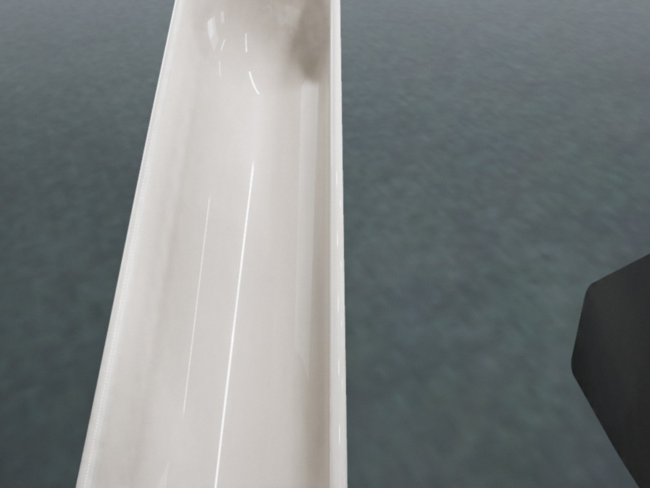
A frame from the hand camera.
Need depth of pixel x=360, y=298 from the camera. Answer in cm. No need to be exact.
18 cm from the camera.
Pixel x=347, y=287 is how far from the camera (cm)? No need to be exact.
19 cm, roughly.
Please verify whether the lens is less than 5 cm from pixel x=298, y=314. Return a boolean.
false
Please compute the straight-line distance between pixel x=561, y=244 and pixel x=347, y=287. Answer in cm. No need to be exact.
Roughly 7 cm.
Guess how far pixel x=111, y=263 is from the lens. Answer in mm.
Close to 197 mm.
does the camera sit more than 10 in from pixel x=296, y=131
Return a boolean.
false
